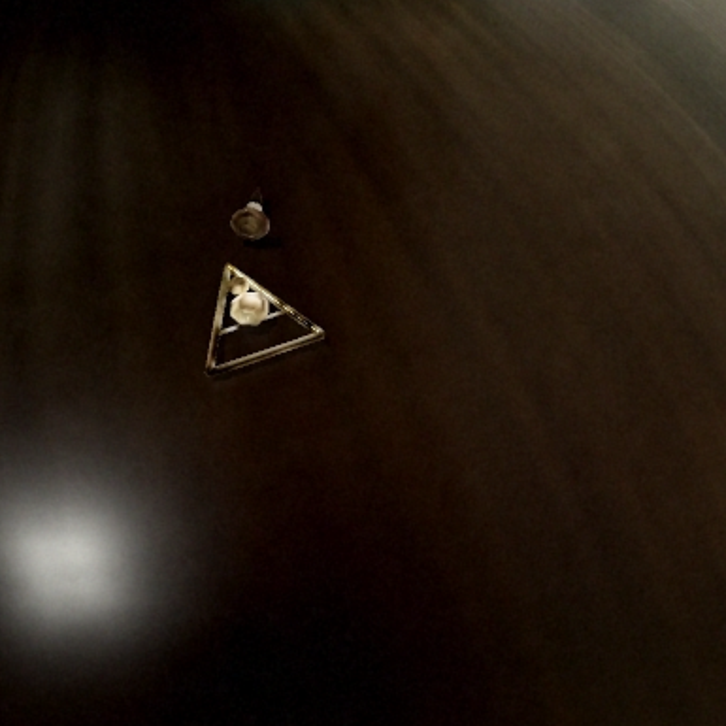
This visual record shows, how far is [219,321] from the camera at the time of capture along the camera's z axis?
75 millimetres

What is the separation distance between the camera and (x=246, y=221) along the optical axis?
8.0 centimetres

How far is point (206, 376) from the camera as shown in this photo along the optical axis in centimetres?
7.2

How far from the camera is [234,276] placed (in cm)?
8.0

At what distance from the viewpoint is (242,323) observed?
75mm

